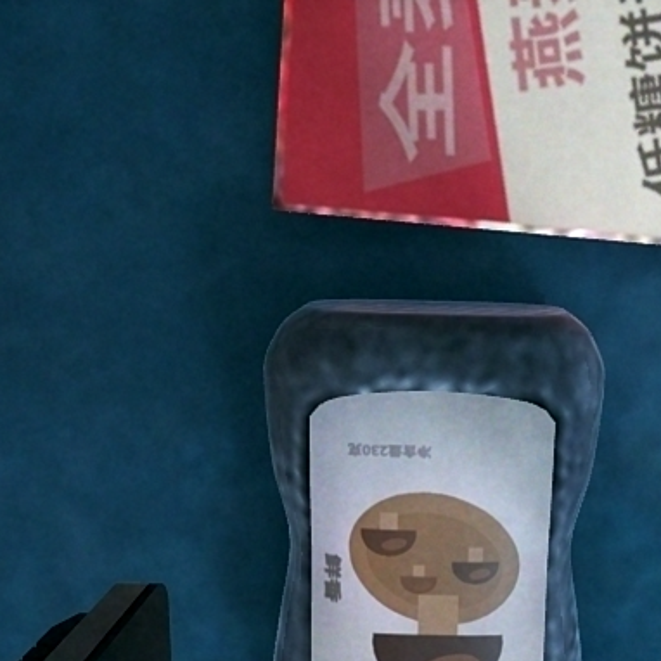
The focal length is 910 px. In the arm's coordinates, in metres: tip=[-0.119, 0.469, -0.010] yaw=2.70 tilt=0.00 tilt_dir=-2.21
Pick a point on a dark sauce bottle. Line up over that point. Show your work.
Dark sauce bottle: at (461, 481)
Going straight down, the gripper lands at: (437, 570)
Offset right in the picture ≈ 0.004 m
Offset up in the picture ≈ 0.018 m
Picture right, in the arm's axes = (cos(yaw), sin(yaw)) = (cos(2.70), sin(2.70)) = (-0.904, 0.427)
Picture up, in the arm's axes = (-sin(yaw), cos(yaw)) = (-0.427, -0.904)
Move = offset right × picture right + offset up × picture up = 0.004 × (-0.904, 0.427) + 0.018 × (-0.427, -0.904) = (-0.011, -0.015) m
New position = tip + move = (-0.119, 0.469) + (-0.011, -0.015) = (-0.130, 0.454) m
Distance to move = √((-0.011)² + (-0.015)²) = 0.019 m
Lined up before moving (within 0.02 m)? 0.019 < 0.02, so yes
